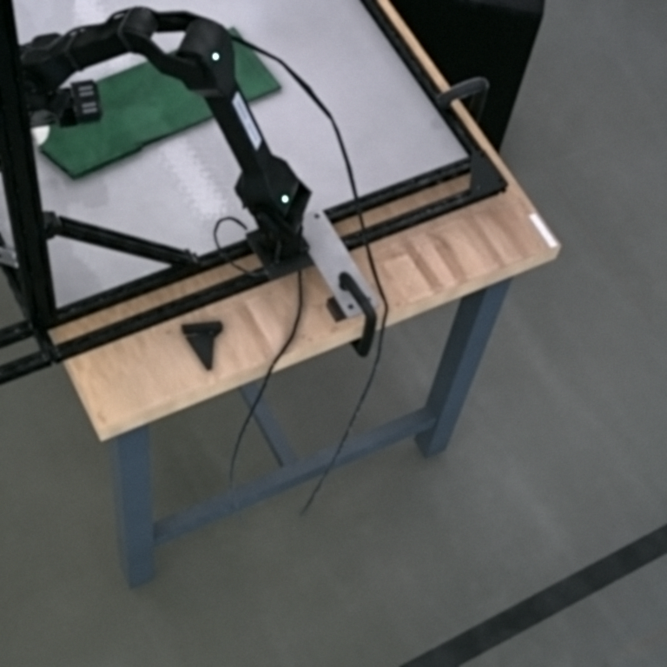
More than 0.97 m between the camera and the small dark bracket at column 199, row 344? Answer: yes
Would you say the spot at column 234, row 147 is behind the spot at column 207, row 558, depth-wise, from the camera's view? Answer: no
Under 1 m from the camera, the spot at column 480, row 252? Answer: no
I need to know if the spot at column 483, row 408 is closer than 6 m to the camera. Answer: yes
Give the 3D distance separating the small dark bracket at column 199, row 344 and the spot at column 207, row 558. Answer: 0.8 m
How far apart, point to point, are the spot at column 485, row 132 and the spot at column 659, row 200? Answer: 0.5 m
